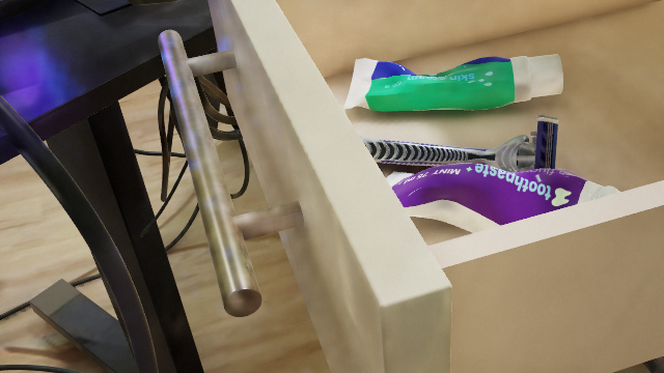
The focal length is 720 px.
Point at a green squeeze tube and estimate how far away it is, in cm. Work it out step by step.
Position in the image: (416, 92)
Endpoints: (350, 85), (532, 82)
Apparent span = √((532 − 350)² + (85 − 82)²) = 182 px
Actual span ≈ 9.9 cm
Depth = focal length × actual span / apparent span = 720 × 9.9 / 182 = 39.2 cm
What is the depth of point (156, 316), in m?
0.889
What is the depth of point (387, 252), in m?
0.172
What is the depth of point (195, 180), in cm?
26.6
